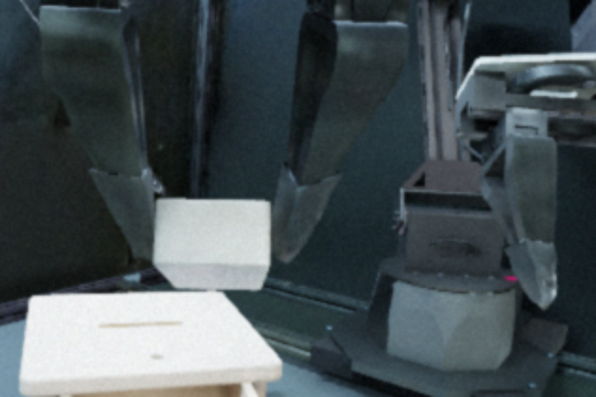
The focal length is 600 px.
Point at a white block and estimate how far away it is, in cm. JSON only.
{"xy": [234, 262], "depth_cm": 18.6}
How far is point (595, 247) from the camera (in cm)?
66.9
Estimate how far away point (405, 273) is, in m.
0.56
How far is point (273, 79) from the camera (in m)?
0.83
